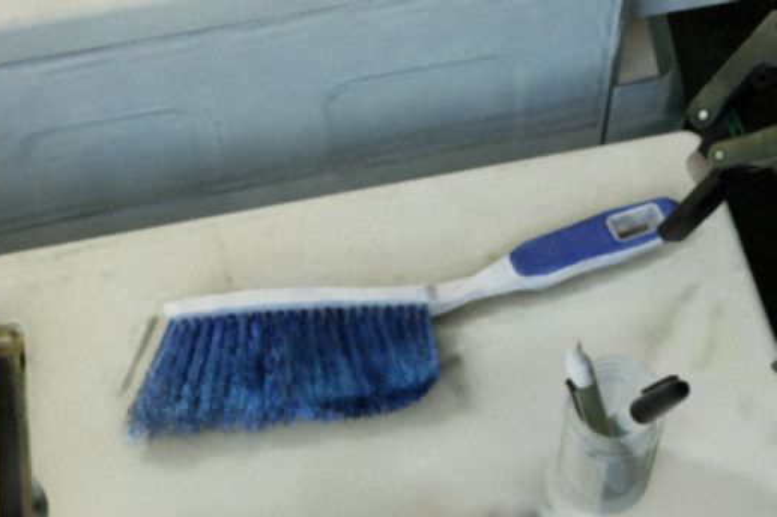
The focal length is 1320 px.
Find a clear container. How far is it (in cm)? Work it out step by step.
Location: (603, 469)
Endpoints: (560, 446), (651, 468)
Size in the image = √((651 - 560)² + (468 - 446)²) = 94 px
Real size ≈ 4.4 cm
Depth = focal length · real size / size in the image = 1320 · 4.4 / 94 = 61.8 cm
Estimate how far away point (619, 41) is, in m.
0.827
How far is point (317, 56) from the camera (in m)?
0.805
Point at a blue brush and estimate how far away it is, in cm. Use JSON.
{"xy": [211, 320], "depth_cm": 71.2}
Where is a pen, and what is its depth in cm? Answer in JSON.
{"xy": [579, 385], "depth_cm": 56.5}
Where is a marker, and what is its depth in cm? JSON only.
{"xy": [668, 386], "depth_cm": 54.4}
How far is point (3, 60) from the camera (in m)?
0.774
